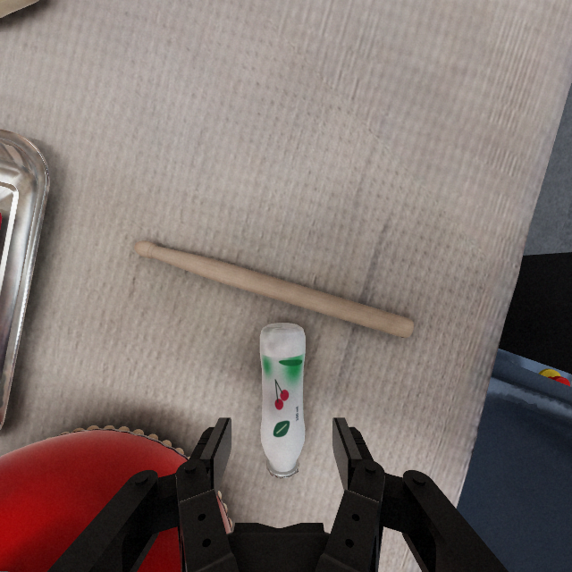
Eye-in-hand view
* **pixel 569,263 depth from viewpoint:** 12.2 inches
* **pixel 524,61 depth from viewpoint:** 8.3 inches
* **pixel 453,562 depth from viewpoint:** 3.1 inches
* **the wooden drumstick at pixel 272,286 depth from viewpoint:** 8.0 inches
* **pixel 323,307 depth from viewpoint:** 8.0 inches
